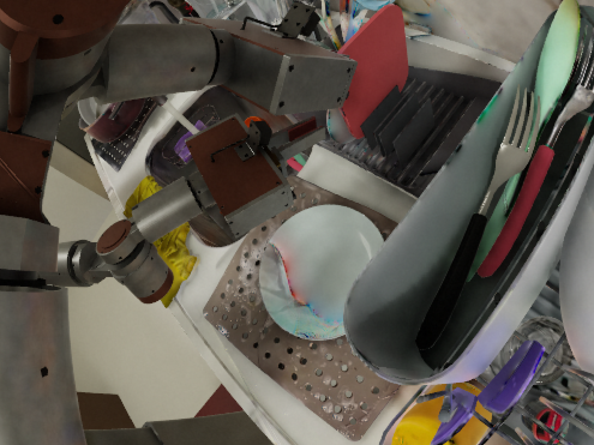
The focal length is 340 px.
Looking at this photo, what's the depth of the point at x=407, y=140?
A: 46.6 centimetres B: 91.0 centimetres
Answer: A
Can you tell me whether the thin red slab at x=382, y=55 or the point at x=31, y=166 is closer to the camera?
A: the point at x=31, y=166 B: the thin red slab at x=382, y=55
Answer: A
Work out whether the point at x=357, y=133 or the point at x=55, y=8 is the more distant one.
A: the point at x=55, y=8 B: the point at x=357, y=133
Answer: B
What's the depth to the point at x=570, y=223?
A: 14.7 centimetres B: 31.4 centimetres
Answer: A
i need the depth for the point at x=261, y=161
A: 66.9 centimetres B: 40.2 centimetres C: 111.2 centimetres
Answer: B
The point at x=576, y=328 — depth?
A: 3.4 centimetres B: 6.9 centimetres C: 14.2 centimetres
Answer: C
